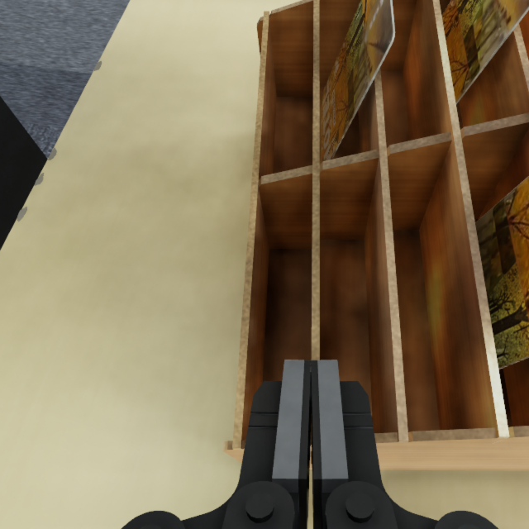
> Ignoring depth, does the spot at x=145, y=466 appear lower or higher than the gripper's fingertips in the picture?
lower
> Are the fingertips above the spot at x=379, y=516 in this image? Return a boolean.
true
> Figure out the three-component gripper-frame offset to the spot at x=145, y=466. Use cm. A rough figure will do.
left by 7 cm, down by 10 cm, forward by 6 cm
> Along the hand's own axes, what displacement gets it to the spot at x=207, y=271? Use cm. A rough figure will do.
left by 6 cm, down by 4 cm, forward by 14 cm
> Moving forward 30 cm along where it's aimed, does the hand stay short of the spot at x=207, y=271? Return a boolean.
false
